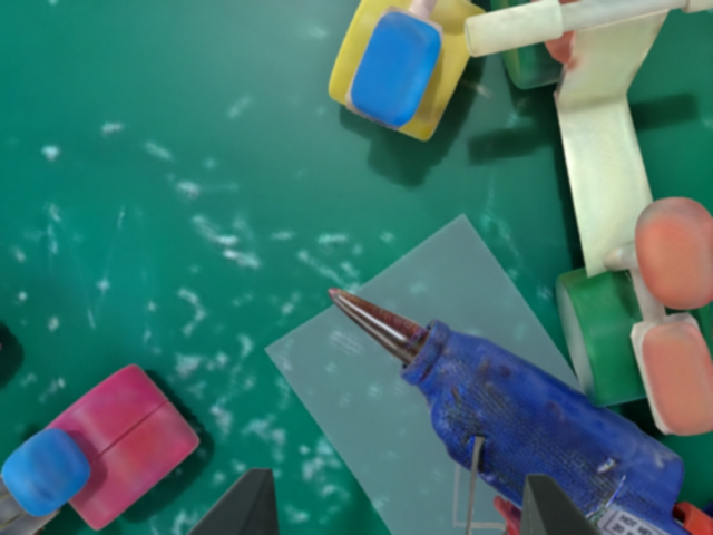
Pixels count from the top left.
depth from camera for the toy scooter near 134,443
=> 195 millimeters.
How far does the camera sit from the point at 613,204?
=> 192 millimeters.
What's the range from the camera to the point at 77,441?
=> 193 millimeters.
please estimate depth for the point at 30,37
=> 219 millimeters.
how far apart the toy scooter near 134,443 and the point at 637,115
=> 143 millimeters.
